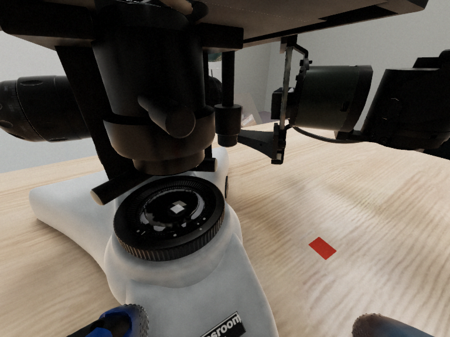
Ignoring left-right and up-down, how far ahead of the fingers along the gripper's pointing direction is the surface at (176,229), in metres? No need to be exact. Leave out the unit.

0.03

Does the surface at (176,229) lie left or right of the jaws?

left

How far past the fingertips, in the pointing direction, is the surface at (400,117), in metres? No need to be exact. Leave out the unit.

0.07

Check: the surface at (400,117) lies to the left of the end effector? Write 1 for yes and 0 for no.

0

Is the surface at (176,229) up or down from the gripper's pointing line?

up

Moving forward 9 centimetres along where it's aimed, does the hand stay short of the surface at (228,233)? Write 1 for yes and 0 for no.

0

